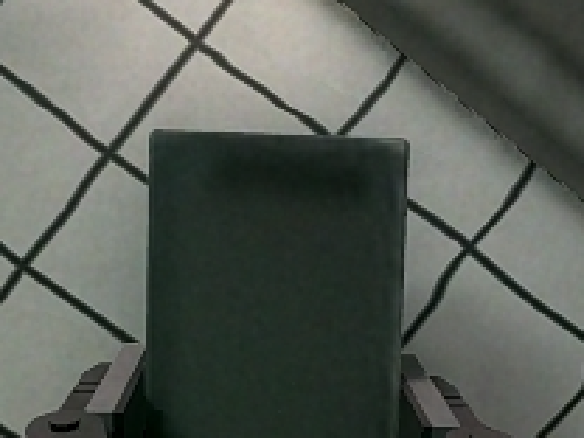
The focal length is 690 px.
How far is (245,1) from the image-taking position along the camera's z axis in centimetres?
19.8

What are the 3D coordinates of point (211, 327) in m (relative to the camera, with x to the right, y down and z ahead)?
(-0.015, 0.021, 0.130)

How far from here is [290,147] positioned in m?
0.136

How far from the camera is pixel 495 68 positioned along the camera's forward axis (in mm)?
196

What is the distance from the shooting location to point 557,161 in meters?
0.199

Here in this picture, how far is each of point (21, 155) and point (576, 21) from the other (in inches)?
5.81

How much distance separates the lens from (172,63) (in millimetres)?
194

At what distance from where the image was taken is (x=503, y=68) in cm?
19.5

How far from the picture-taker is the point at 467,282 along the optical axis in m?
0.195

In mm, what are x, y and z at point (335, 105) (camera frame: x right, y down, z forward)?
(12, -30, 197)

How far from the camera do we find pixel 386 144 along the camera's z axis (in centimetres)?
13.7

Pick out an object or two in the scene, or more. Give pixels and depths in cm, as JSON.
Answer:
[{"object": "dark grey box", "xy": [293, 313], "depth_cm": 13.2}]
